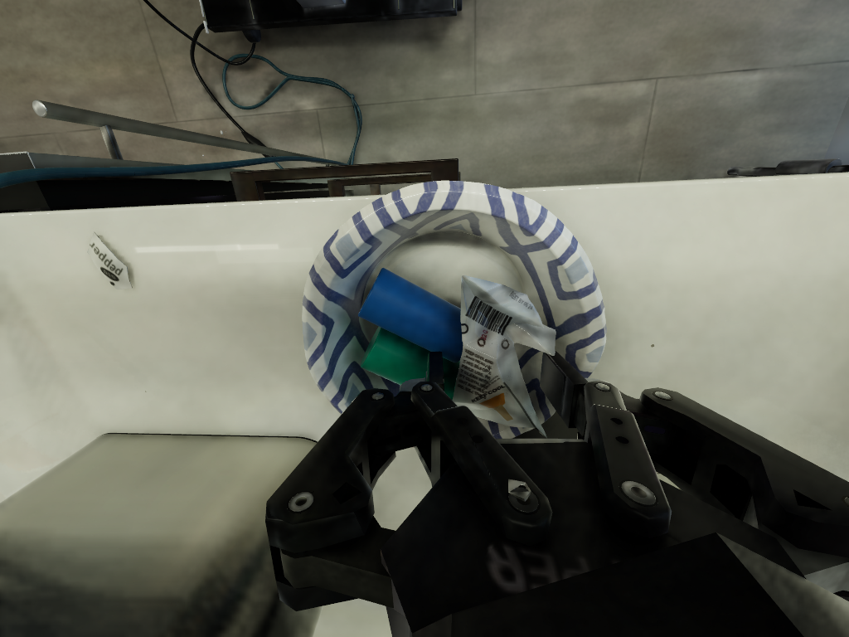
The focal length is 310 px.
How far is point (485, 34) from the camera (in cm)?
81.1
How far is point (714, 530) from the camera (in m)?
0.067
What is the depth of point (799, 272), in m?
0.164
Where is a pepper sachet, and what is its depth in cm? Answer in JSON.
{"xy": [98, 253], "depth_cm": 20.6}
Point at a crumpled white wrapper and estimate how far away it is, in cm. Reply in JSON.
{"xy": [512, 318], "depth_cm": 15.7}
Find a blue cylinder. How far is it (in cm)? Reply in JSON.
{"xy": [415, 318], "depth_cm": 15.8}
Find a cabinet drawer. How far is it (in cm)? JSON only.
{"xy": [442, 167], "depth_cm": 26.7}
